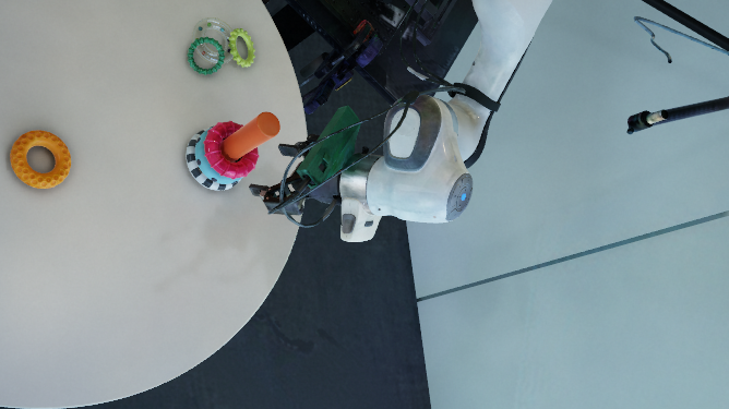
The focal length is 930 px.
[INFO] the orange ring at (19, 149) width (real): 0.1 meters
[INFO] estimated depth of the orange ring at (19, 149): 1.3 meters
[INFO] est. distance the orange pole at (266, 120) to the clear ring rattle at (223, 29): 0.3 meters
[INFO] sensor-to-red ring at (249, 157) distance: 1.5 meters
